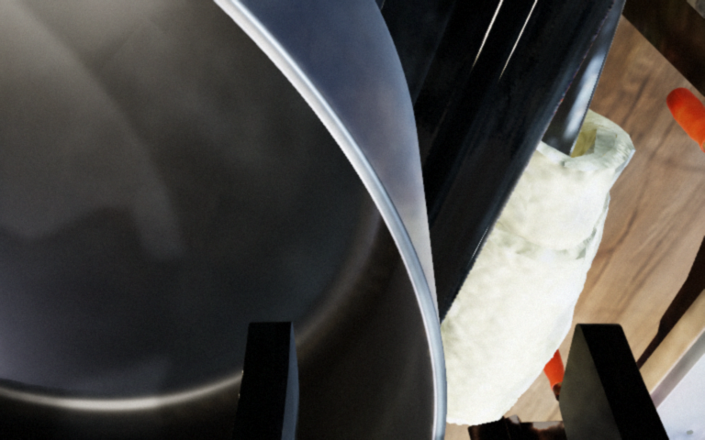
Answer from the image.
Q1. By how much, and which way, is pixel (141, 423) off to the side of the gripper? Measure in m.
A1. Roughly 0.08 m to the left for pixel (141, 423).

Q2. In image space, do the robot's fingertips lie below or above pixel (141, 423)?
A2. The robot's fingertips appear above pixel (141, 423) in the photo.

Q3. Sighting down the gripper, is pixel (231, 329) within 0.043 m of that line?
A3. No.

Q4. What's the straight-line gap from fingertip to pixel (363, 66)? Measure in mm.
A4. Something like 53 mm.

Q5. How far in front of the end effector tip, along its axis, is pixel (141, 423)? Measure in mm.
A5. Roughly 62 mm ahead of the tips.

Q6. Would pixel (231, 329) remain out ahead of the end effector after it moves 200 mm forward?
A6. No.

